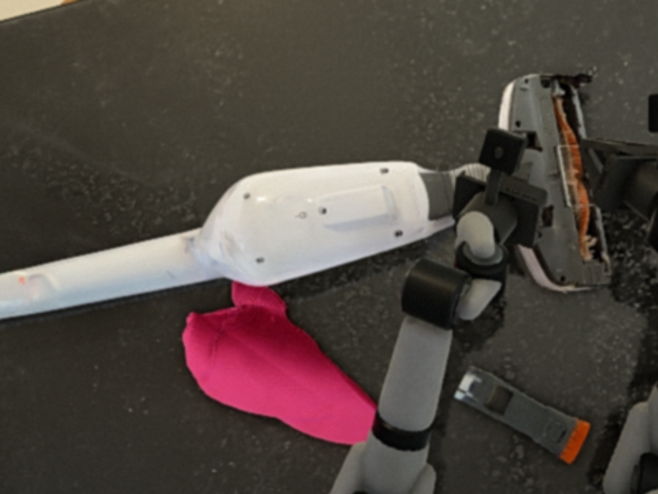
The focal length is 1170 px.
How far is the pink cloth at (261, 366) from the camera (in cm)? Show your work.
Real size ≈ 21.4 cm
Opposite edges: (213, 313), (328, 440)
Size in pixels = √((328 − 213)² + (440 − 313)²) = 171 px
Distance = focal length × real size / size in pixels = 1170 × 21.4 / 171 = 146.4 cm
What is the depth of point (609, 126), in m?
1.468
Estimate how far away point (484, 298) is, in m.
1.197
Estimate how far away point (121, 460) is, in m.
1.479
